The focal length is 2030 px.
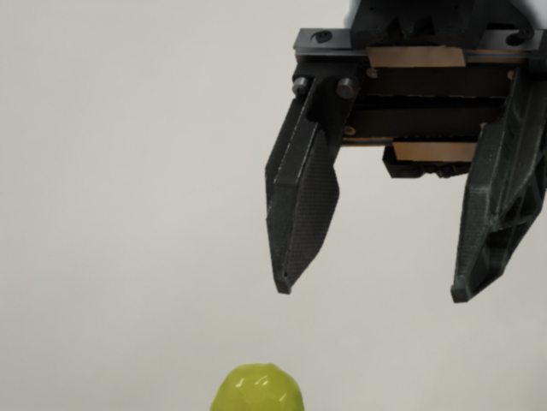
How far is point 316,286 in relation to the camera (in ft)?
2.822

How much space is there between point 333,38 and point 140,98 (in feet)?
1.042

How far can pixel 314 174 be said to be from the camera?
0.583 metres

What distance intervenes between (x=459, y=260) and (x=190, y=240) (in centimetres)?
34.9

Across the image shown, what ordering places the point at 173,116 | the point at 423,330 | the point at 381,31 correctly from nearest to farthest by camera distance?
the point at 381,31 < the point at 423,330 < the point at 173,116

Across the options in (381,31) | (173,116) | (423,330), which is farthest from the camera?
(173,116)

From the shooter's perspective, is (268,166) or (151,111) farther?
(151,111)

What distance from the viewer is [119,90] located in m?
0.919

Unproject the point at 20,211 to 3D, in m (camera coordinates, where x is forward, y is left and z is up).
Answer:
(0.915, 0.114, -0.003)

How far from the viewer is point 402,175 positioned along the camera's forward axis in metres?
0.627

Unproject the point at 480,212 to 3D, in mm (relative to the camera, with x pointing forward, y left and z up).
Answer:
(550, -56, -2)

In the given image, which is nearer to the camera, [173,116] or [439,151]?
[439,151]

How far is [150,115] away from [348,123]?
0.300 m

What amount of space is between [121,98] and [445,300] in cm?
18.2

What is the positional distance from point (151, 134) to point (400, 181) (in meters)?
0.119

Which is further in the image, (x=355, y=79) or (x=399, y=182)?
(x=399, y=182)

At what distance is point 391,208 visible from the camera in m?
0.861

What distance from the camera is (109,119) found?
916mm

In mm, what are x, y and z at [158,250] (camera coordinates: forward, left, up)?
(888, 50, -20)

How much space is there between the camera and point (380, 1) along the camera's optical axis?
0.595 m

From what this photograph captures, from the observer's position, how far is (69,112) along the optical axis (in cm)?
92.3

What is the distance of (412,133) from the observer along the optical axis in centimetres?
61.7

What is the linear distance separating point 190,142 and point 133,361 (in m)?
0.101
